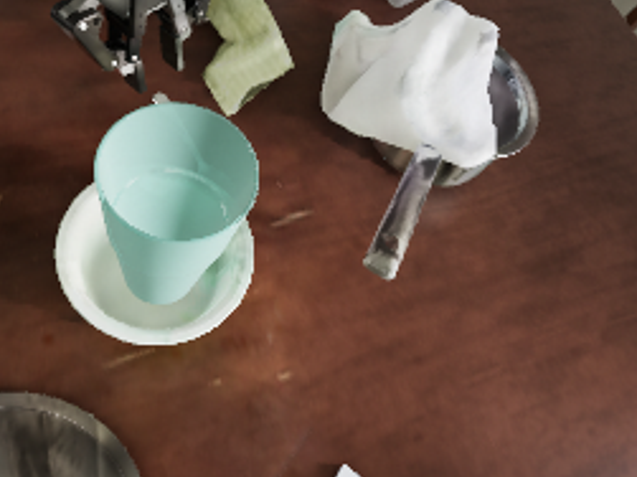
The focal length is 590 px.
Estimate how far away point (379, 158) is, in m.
0.572
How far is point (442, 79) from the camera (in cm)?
48.2
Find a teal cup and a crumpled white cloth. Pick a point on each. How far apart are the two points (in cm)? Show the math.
Teal cup: pixel (163, 229), depth ~ 45.1 cm
Crumpled white cloth: pixel (430, 102), depth ~ 48.4 cm
Offset in the image plane ~ 23.5 cm
Depth offset = 48.4 - 45.1 = 3.3 cm
Straight-line distance = sqrt(offset in the image plane**2 + depth offset**2) = sqrt(23.5**2 + 3.3**2) = 23.7 cm
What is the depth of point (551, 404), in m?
0.492
